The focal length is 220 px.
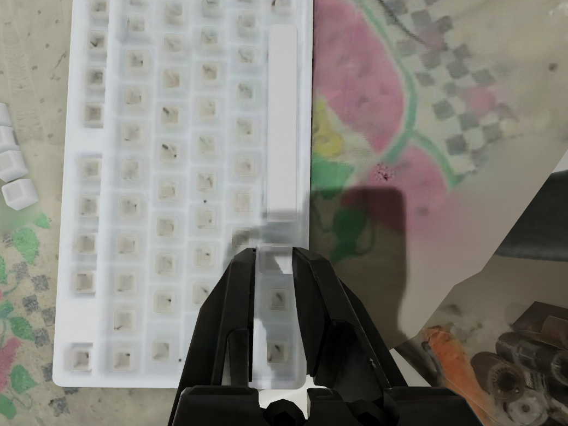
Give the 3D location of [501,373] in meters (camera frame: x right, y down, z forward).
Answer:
(0.692, 0.527, 0.762)

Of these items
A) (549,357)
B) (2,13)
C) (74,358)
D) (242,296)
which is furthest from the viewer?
(549,357)

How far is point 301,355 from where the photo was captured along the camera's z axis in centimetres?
11.0

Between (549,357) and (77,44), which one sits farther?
(549,357)

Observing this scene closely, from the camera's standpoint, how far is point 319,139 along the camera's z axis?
0.441 feet

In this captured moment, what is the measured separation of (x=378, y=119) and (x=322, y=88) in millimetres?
37

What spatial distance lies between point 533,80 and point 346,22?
105 millimetres

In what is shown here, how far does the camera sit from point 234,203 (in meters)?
0.12

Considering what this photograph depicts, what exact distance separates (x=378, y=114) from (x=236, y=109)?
0.08 meters

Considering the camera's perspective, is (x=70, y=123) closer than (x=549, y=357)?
Yes

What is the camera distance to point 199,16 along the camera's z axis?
0.415ft

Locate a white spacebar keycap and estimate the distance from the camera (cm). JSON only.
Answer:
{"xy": [281, 206], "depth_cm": 11.6}

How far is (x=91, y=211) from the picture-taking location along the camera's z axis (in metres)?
0.11

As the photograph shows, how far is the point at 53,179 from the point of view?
4.97 inches

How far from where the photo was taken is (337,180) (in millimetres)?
132

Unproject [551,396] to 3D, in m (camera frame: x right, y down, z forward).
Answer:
(0.856, 0.604, 0.776)

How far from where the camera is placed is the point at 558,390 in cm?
75.9

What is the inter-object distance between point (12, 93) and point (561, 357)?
1.29m
